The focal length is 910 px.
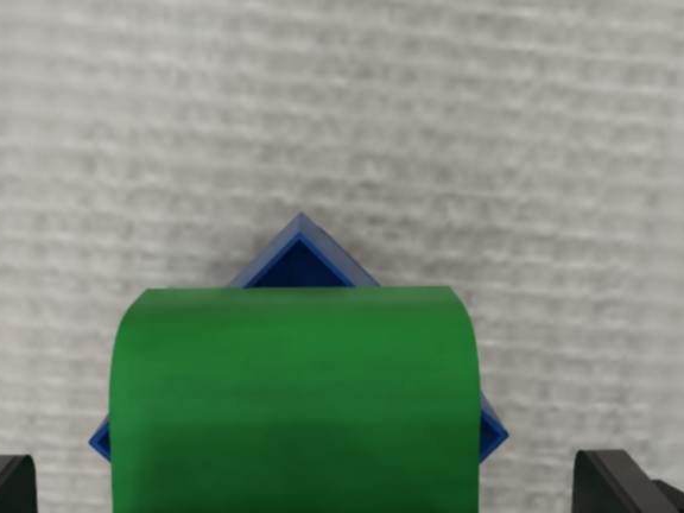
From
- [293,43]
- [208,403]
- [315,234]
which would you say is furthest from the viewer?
[293,43]

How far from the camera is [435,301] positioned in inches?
6.84

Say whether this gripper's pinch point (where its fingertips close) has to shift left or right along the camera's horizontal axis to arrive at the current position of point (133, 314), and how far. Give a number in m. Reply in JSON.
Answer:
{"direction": "left", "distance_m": 0.032}

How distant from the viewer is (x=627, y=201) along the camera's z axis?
0.246 metres

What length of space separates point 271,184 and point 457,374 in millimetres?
103

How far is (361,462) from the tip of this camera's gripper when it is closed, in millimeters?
11

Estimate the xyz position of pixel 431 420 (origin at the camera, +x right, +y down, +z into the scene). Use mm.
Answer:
(15, 28, 155)

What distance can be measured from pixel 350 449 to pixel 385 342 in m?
0.019

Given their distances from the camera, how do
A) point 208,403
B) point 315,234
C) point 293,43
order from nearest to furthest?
1. point 208,403
2. point 315,234
3. point 293,43

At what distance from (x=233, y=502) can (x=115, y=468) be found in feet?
0.068

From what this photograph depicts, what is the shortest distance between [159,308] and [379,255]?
0.293 feet

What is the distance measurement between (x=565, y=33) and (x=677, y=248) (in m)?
0.066

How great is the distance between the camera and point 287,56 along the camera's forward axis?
238 millimetres

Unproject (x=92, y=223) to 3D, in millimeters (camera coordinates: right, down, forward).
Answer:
(-66, -9, 243)

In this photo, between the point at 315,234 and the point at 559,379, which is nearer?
the point at 315,234

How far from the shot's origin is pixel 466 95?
0.790 ft

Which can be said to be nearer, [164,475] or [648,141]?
[164,475]

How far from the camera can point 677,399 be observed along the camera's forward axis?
10.04 inches

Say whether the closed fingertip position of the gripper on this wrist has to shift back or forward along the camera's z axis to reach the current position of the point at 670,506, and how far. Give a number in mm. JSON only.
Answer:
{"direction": "back", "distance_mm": 30}

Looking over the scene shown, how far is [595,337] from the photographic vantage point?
0.252m

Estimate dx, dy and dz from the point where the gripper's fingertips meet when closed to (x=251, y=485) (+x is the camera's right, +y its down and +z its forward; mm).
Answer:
(-10, 0, 4)

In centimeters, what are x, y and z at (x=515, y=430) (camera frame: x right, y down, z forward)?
(4.9, 4.9, 25.5)

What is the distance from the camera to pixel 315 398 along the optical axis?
0.506 feet

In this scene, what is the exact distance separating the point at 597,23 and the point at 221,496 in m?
0.158

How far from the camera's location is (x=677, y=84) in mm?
242

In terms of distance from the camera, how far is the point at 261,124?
24.0 centimetres
